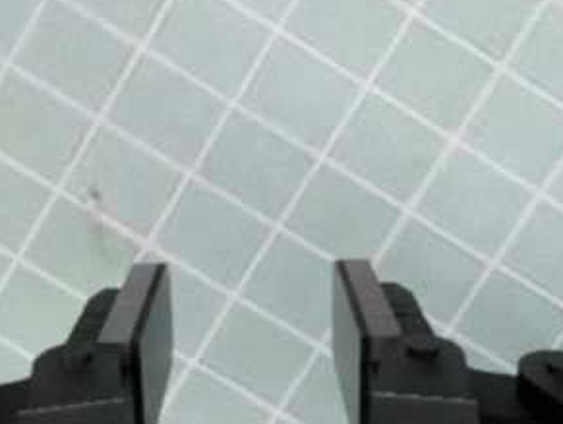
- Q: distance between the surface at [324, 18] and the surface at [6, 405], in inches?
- 10.9 in.
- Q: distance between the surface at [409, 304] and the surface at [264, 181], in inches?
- 9.0 in.
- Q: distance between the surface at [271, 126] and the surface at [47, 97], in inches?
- 4.1 in.
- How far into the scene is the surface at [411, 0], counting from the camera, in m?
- 0.354 m.
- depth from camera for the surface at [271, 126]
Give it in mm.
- 364 mm.
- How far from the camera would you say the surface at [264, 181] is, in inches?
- 14.5 in.
